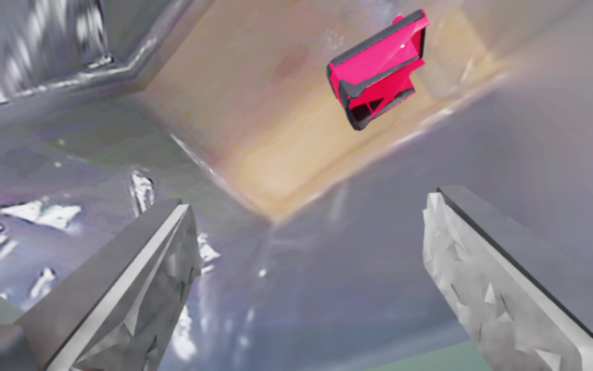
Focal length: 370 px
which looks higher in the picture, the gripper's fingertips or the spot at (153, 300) the gripper's fingertips
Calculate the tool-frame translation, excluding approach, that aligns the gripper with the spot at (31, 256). left 20.8 cm, down 11.4 cm
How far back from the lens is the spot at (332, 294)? 32.2 cm
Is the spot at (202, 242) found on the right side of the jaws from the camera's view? nope
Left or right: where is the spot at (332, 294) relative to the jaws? right
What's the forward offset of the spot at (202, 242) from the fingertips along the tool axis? 31.7 cm
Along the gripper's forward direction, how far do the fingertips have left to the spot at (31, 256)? 18.8 cm
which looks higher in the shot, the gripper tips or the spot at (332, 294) the gripper tips
